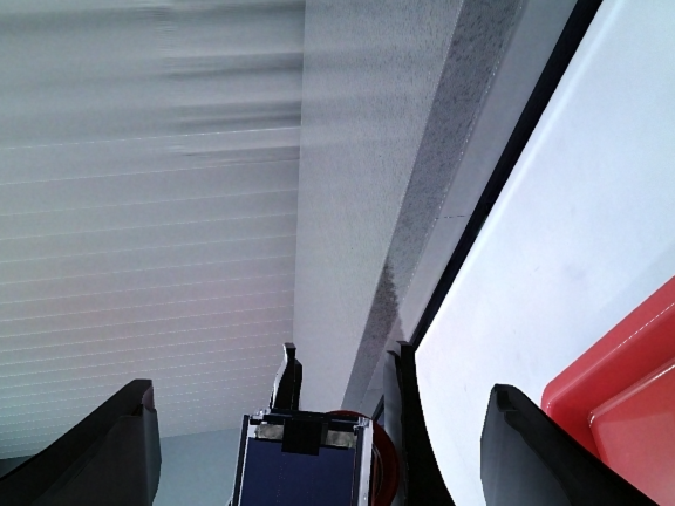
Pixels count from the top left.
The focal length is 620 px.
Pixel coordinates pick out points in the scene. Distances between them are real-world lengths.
* **line length the point at (482, 150) to the point at (47, 483):** 501 mm
* **line length the point at (288, 389) to the point at (367, 250):** 555 mm
* **line length the point at (627, 460) to the point at (345, 469):** 347 mm
